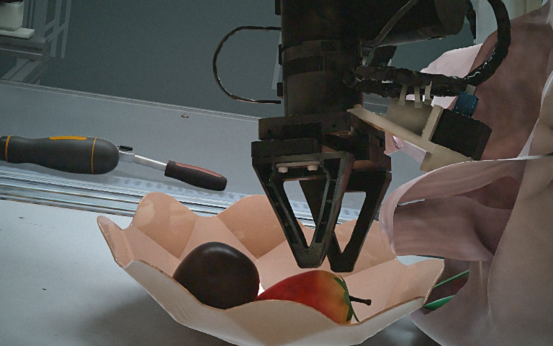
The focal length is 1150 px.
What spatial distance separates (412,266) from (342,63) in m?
0.174

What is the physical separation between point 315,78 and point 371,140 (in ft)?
0.199

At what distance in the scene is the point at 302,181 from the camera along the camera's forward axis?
33.81 inches

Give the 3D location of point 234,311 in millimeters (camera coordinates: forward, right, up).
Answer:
(724, -26, -87)

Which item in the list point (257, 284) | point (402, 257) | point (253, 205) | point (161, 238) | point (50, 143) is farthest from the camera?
point (50, 143)

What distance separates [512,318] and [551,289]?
3.2 centimetres

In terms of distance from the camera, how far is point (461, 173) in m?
0.710

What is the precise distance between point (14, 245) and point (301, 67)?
0.997 feet

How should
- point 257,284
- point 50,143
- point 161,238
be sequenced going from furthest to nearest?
point 50,143, point 161,238, point 257,284

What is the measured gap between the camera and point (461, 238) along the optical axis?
0.742 m

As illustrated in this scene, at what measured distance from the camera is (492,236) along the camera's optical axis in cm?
76.6

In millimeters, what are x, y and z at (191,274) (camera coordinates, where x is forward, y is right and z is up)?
(775, -57, -68)

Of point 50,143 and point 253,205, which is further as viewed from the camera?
point 50,143

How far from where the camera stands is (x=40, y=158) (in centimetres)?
116.6

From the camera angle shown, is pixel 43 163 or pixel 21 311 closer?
pixel 21 311

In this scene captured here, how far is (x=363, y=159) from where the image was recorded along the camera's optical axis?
79.3cm

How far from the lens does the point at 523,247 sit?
71.6 centimetres

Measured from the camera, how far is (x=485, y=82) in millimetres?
968

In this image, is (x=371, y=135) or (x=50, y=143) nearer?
(x=371, y=135)

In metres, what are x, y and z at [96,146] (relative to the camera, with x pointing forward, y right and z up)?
(1.162, -0.181, 0.026)

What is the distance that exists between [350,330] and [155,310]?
0.559 ft

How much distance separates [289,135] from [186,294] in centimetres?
12.7

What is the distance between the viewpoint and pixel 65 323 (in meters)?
0.799
